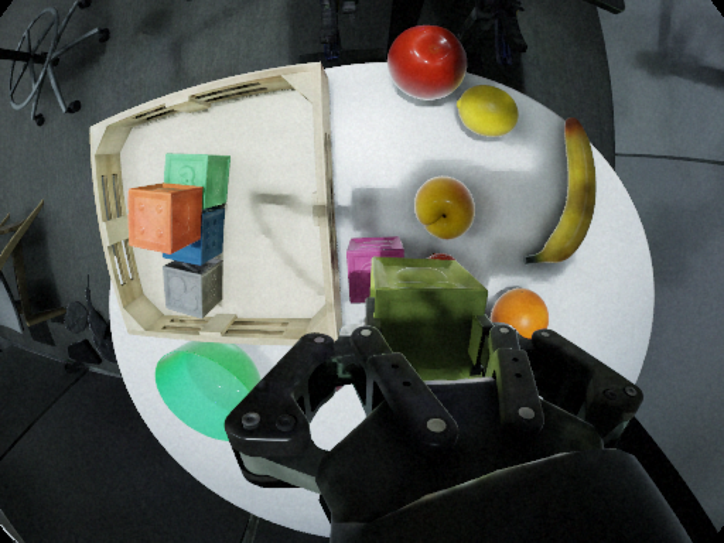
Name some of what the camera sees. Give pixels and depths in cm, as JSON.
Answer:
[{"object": "swivel chair", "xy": [71, 108], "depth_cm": 84.2}, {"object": "red apple", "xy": [429, 57], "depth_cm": 20.6}, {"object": "orange block", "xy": [170, 219], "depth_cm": 21.7}, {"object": "yellow banana", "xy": [580, 153], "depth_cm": 25.6}, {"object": "green block", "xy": [214, 194], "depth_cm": 28.8}, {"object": "yellow-orange fruit", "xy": [444, 204], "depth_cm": 25.9}]

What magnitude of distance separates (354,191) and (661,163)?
115.8cm

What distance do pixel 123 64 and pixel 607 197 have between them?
1715 mm

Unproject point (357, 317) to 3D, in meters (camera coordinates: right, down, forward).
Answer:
(-0.006, 0.055, 0.363)

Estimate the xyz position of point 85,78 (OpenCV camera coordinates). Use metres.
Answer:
(-1.382, -0.965, 0.844)

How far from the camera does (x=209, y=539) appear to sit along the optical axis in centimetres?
60.7

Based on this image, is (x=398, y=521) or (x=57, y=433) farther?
(x=57, y=433)

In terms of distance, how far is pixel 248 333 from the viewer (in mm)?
338

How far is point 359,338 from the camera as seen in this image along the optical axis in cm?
11.6

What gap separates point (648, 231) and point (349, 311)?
3.877ft

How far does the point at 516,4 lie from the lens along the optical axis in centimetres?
23.9

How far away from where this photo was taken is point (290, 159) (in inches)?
11.86

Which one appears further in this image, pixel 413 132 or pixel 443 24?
pixel 443 24

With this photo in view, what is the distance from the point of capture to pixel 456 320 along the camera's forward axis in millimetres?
142

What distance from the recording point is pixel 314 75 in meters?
0.229

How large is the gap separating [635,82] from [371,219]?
1273 mm

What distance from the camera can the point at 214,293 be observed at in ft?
1.091

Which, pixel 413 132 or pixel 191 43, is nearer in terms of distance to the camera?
pixel 413 132
